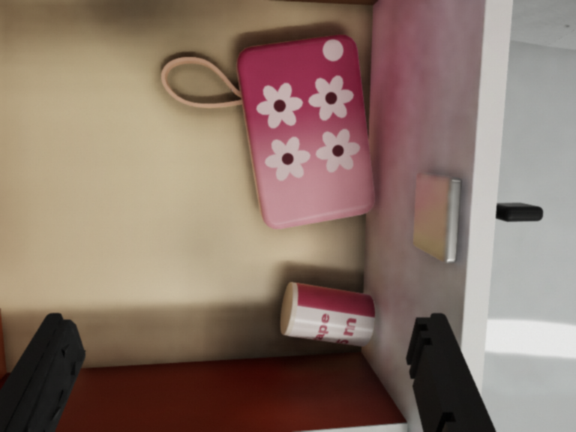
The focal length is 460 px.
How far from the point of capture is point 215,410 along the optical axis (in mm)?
304

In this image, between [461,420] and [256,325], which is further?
[256,325]

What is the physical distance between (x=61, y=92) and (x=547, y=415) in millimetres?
831

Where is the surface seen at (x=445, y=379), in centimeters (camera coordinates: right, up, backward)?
(3.3, -3.4, -9.7)

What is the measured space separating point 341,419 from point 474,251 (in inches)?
5.80

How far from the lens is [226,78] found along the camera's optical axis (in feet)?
1.073

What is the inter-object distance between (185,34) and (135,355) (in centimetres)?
24.6

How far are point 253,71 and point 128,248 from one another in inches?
6.31

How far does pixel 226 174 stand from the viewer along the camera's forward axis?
350mm

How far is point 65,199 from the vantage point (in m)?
0.337

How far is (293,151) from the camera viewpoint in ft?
1.072

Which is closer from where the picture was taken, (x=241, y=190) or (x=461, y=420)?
(x=461, y=420)

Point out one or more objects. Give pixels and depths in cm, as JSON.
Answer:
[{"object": "pink case", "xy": [311, 167], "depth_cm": 33.0}]

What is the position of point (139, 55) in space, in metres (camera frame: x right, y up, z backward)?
(-0.106, 0.114, -0.328)

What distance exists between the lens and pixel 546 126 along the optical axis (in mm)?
687

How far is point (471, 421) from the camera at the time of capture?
90 mm

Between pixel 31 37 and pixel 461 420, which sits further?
pixel 31 37

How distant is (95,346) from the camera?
358 millimetres
